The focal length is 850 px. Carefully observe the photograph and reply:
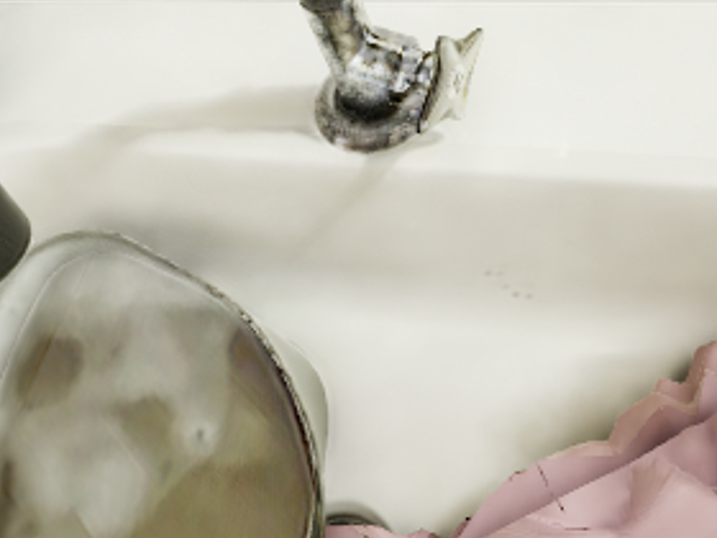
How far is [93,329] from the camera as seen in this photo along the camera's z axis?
417 mm

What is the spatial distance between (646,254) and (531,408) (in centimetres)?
9.0

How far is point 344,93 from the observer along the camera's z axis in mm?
357

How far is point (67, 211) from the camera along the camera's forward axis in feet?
1.486

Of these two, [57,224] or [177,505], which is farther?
[57,224]

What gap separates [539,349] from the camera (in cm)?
40.5

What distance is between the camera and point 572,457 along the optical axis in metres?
0.352

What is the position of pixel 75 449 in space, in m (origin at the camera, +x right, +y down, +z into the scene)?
(-0.131, 0.083, 0.407)

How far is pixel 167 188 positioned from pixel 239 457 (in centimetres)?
13.4

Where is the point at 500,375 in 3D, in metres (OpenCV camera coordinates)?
(0.067, 0.049, 0.407)

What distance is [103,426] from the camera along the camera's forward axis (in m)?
0.405

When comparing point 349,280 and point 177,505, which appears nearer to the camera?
point 177,505

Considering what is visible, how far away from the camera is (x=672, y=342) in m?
0.384

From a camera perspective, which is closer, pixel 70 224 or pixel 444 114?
pixel 444 114

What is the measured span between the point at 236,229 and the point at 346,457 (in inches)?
4.80

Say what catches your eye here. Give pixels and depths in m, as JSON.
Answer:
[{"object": "tap handle", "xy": [441, 93], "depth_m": 0.318}]

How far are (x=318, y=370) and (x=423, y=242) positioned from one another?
0.089 metres

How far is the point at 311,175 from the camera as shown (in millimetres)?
381
